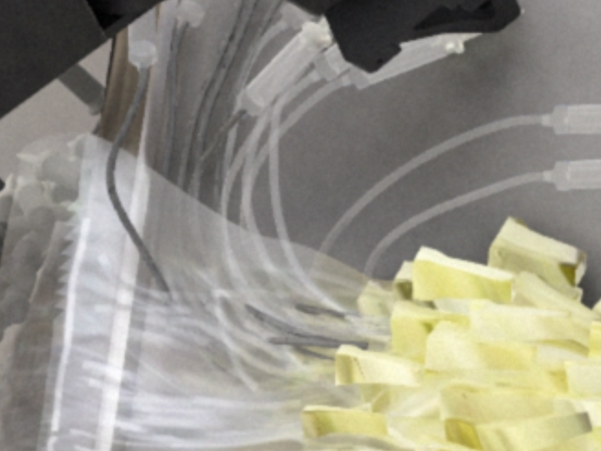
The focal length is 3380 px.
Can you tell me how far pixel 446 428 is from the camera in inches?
51.49

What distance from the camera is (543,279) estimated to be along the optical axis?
4.433 feet

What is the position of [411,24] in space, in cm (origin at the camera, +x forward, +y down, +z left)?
(134.0, -8.0, -4.4)

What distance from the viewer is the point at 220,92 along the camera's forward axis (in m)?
1.453

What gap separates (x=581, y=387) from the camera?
4.270ft

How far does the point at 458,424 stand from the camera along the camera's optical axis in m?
1.306

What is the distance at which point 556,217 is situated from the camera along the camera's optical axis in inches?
54.68

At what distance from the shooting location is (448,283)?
133.4 centimetres

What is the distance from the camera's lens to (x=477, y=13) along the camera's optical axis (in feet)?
4.674

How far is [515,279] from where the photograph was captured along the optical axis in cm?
133.9
